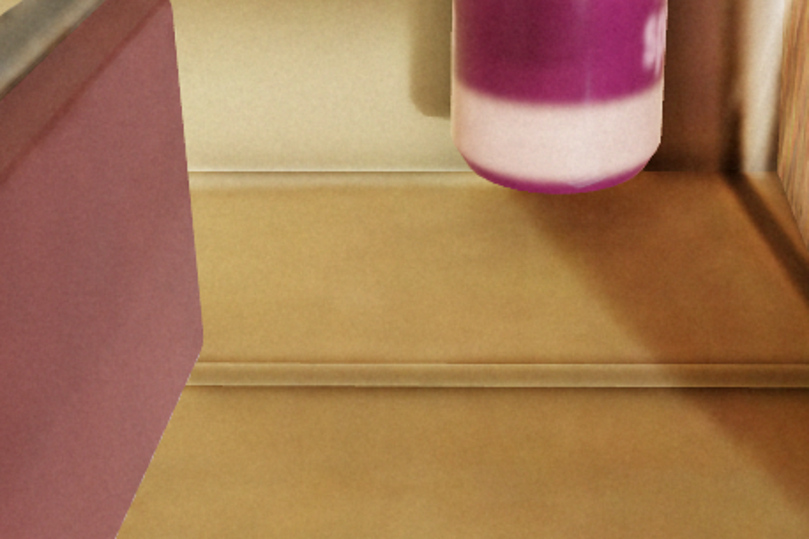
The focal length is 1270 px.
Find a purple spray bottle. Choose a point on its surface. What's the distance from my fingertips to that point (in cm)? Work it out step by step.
Where the fingertips would meet: at (533, 189), depth ≈ 7.5 cm
Purple spray bottle: at (597, 34), depth ≈ 17.1 cm
Ahead = object depth - fingertip depth = 17.1 - 7.5 = 9.6 cm
Right of the fingertips ≈ 0.9 cm
Down from the fingertips ≈ -1.7 cm
Total distance = √(ahead² + right² + down²) = √(9.6² + 0.9² + (-1.7)²) = 9.8 cm
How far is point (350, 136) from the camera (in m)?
0.21
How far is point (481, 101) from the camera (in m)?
0.18
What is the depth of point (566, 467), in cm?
14.7
